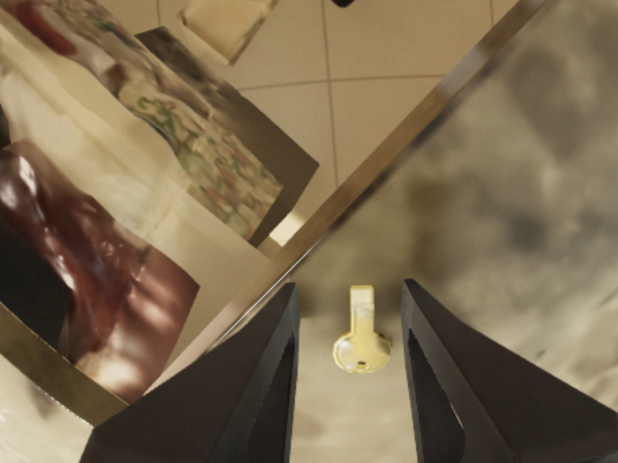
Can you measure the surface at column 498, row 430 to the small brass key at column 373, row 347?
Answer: About 7.9 cm.
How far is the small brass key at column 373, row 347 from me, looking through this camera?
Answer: About 12.1 cm.
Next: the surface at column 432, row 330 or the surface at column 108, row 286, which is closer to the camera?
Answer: The surface at column 432, row 330.
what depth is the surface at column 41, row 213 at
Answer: About 34.7 cm.
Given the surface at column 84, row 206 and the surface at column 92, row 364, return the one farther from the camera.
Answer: The surface at column 84, row 206.
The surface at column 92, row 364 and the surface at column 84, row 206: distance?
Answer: About 16.9 cm.
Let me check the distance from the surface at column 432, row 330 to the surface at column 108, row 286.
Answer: About 38.0 cm.
